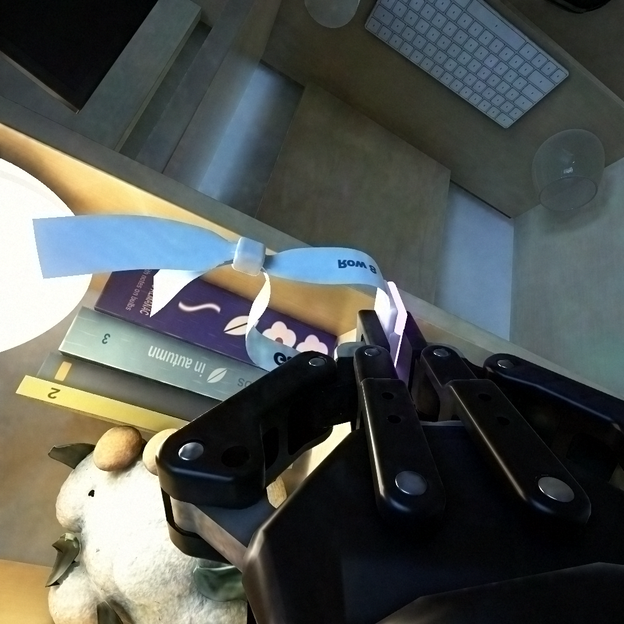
Checking pixel [246, 303] against the clear glass container near [559, 160], the farther from the camera turns out to be the clear glass container near [559, 160].
From the lens, the grey book near [117, 388] is about 28.2 cm away.
In camera coordinates, pixel [371, 131] has a depth of 66.4 cm.
Seen from the camera, the white keyboard near [450, 44] lies at a depth of 52.9 cm.
